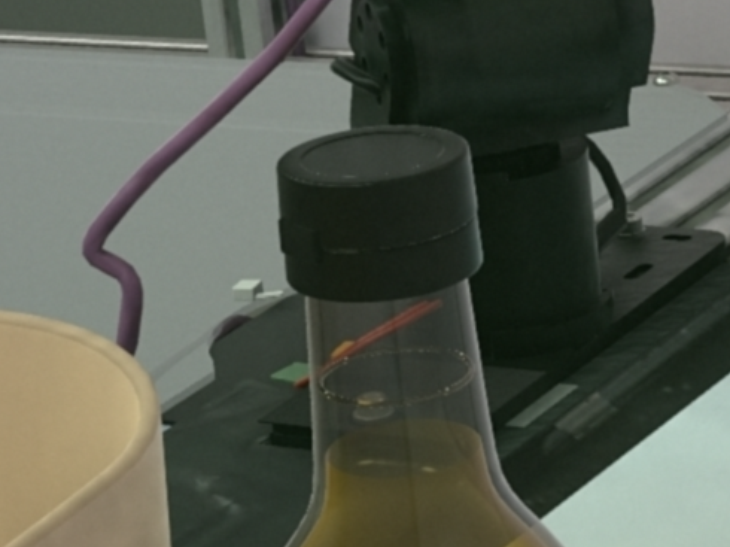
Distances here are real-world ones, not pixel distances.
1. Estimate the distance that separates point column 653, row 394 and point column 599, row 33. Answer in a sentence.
In the real scene, point column 653, row 394 and point column 599, row 33 are separated by 12.1 centimeters, point to point.
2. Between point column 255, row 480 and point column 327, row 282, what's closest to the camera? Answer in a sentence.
Between point column 255, row 480 and point column 327, row 282, the one closer to the camera is point column 327, row 282.
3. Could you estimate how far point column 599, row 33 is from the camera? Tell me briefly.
Point column 599, row 33 is at a depth of 113.2 centimeters.
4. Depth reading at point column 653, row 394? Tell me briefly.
The depth at point column 653, row 394 is 117.2 centimeters.
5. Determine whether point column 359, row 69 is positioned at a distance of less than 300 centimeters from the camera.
yes
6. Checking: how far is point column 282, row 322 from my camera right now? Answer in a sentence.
The camera sees point column 282, row 322 at a depth of 125.6 centimeters.
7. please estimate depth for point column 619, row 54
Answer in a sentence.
The range from the camera to point column 619, row 54 is 113.7 centimeters.
